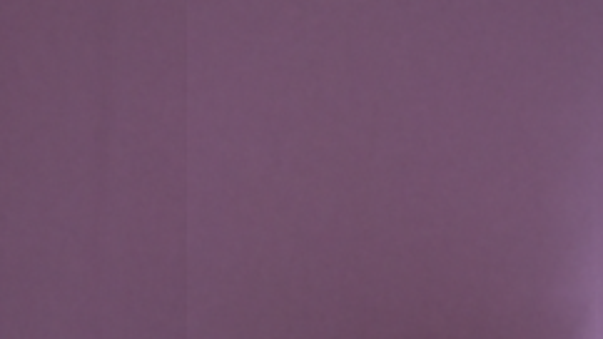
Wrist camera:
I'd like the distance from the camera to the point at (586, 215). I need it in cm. The point at (586, 215) sits about 6.9cm away.
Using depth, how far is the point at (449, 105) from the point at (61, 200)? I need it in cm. Estimated: 3.3cm.
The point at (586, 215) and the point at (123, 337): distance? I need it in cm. They're about 3.9cm apart.
